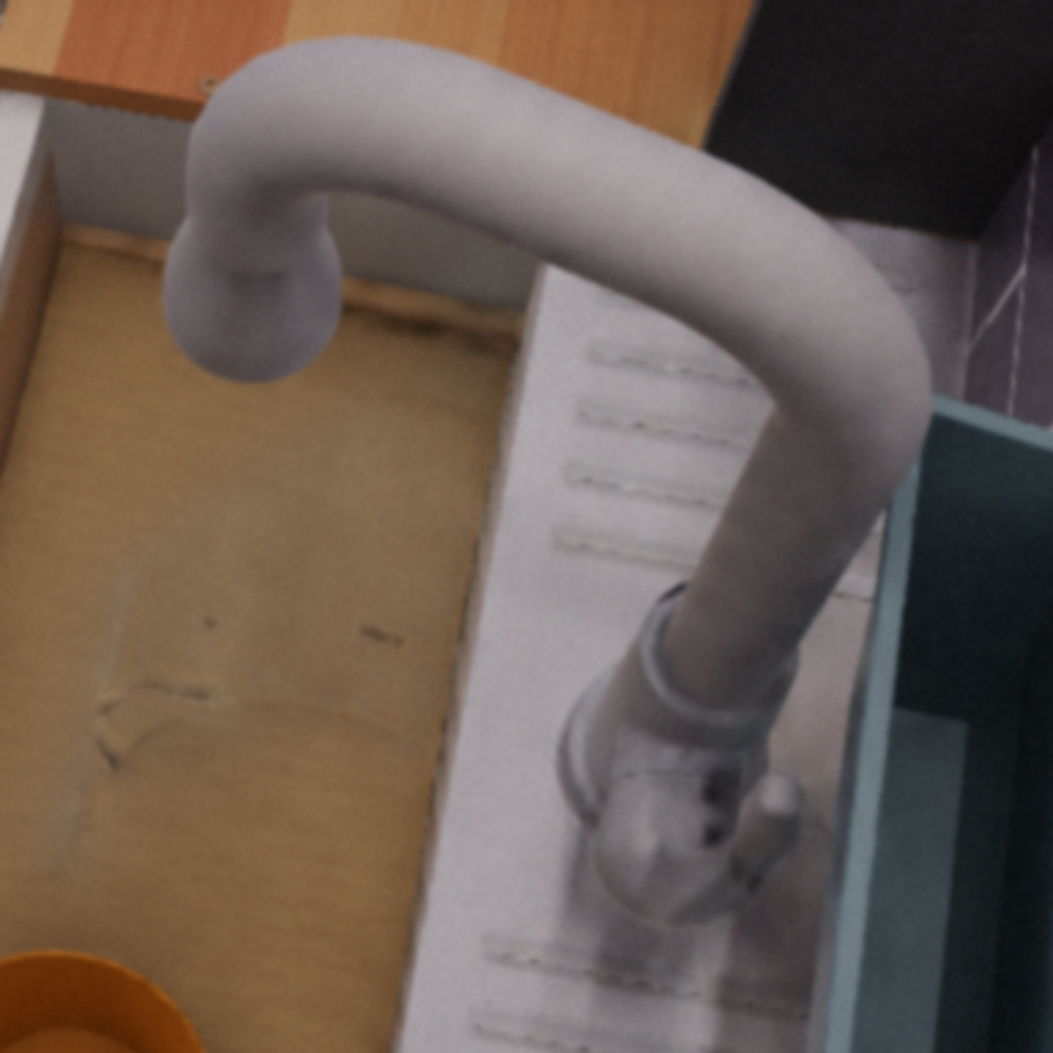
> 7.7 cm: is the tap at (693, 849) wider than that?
no
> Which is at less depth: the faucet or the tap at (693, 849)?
the faucet
